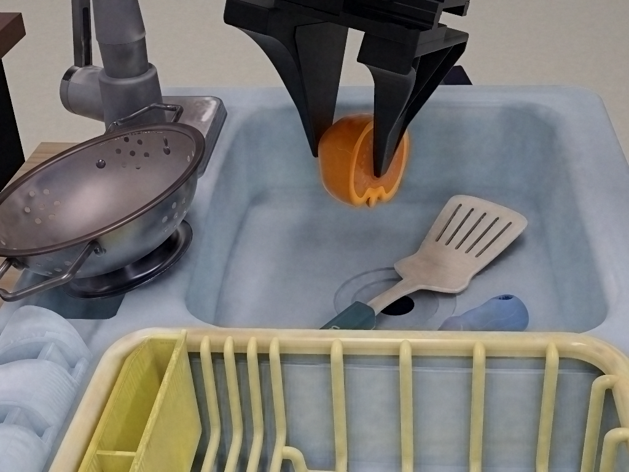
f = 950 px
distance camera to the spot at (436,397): 35 cm.
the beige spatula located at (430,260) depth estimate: 50 cm.
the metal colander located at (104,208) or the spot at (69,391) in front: The spot at (69,391).
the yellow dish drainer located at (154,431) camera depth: 31 cm.
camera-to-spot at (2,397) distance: 30 cm.
